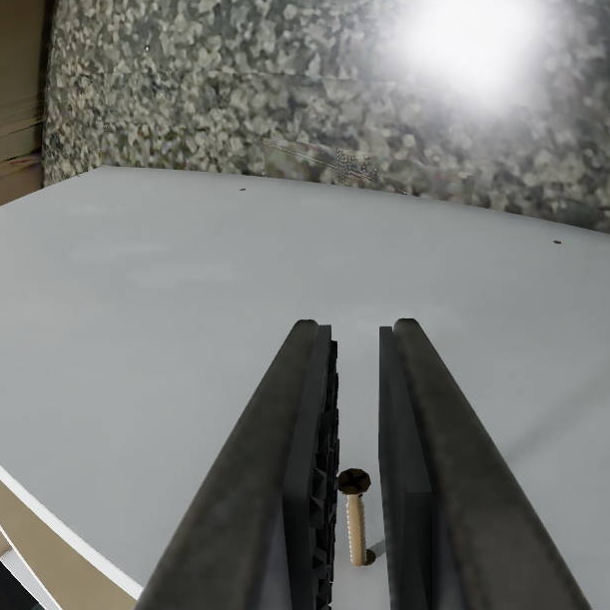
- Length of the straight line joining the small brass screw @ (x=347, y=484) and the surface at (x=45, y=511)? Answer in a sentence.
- They're about 7.9 cm apart.
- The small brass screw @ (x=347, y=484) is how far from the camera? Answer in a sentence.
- The small brass screw @ (x=347, y=484) sits about 8.1 cm away.
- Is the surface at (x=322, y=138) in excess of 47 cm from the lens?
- No
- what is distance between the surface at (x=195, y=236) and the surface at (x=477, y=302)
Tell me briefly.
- ~14.5 cm
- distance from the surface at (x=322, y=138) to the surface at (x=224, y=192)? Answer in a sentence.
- I'd say 7.0 cm.
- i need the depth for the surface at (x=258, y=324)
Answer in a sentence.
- I'd say 17.8 cm.
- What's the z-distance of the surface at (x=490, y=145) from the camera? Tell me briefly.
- Maybe 25.8 cm.
